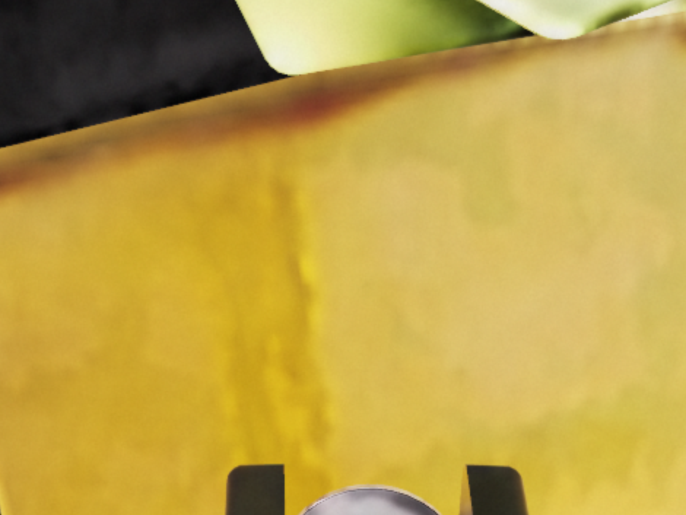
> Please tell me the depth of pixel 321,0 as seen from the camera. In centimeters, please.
19.0
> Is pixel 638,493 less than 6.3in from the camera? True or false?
false
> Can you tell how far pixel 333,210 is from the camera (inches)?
10.6
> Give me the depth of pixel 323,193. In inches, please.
10.5
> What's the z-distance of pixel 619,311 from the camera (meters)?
0.283
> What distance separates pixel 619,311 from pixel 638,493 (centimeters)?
3.9
